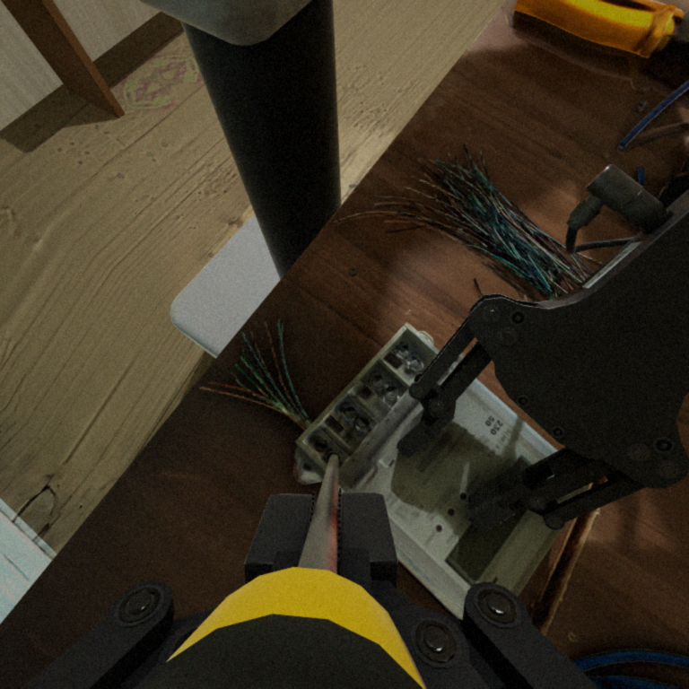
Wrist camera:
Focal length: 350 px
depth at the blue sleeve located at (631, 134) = 290 millimetres
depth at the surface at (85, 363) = 1117 millimetres
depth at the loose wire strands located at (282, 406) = 210 millimetres
